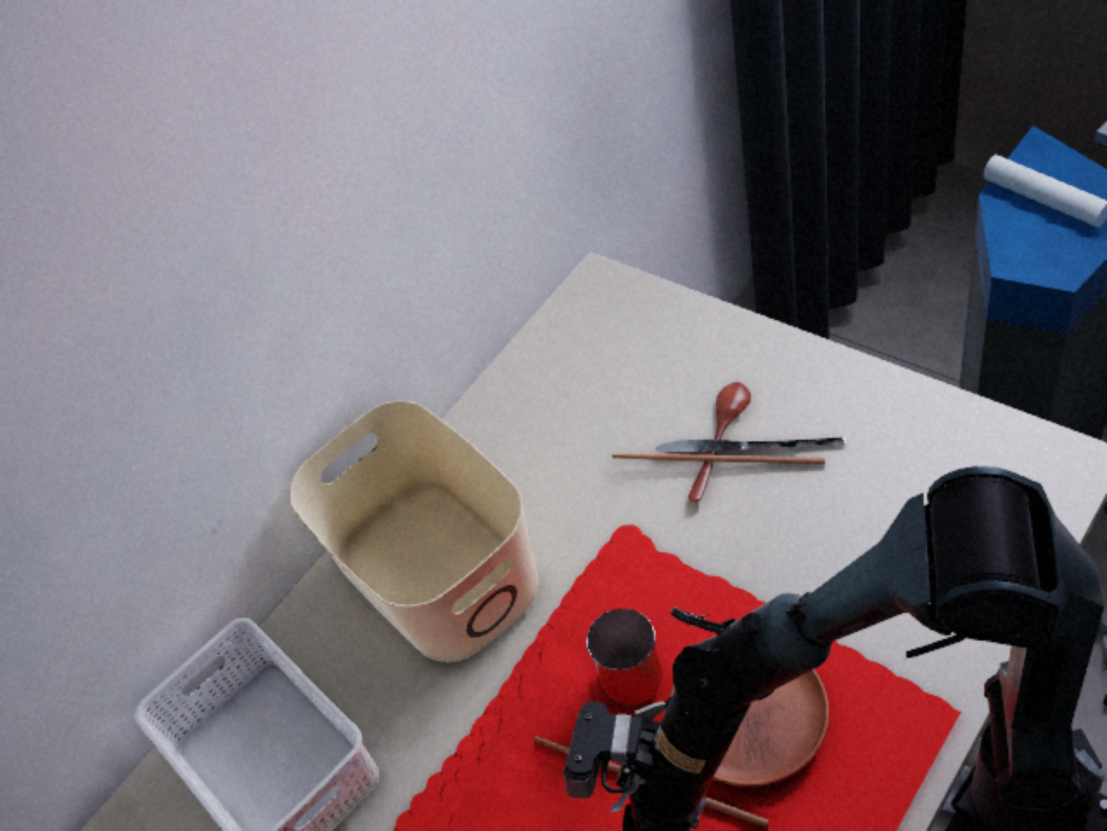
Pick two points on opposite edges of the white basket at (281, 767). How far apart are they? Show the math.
Real size ≈ 14.8 cm
Opposite edges: (197, 799), (321, 690)
Apparent size = √((321 − 197)² + (799 − 690)²) = 165 px
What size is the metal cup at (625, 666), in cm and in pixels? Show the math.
Real size ≈ 9.6 cm
Opposite edges: (615, 609), (633, 704)
Apparent size = √((633 − 615)² + (704 − 609)²) = 97 px
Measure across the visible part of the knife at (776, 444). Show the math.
Real size ≈ 20.8 cm
Opposite edges: (657, 446), (845, 443)
Apparent size = √((845 − 657)² + (446 − 443)²) = 188 px
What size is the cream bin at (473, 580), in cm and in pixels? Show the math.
Real size ≈ 27.6 cm
Opposite edges: (335, 436), (516, 617)
Apparent size = √((516 − 335)² + (617 − 436)²) = 256 px
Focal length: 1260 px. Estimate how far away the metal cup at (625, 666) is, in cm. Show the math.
Distance from the camera = focal length × real size / apparent size = 1260 × 9.6 / 97 = 124.7 cm
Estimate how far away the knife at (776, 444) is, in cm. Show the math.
Distance from the camera = focal length × real size / apparent size = 1260 × 20.8 / 188 = 139.4 cm
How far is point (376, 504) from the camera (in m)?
1.449
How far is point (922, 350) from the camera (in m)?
2.418
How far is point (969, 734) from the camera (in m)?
1.172
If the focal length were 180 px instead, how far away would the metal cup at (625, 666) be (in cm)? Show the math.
Distance from the camera = focal length × real size / apparent size = 180 × 9.6 / 97 = 17.8 cm
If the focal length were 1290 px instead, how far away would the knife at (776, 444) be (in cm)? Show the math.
Distance from the camera = focal length × real size / apparent size = 1290 × 20.8 / 188 = 142.7 cm
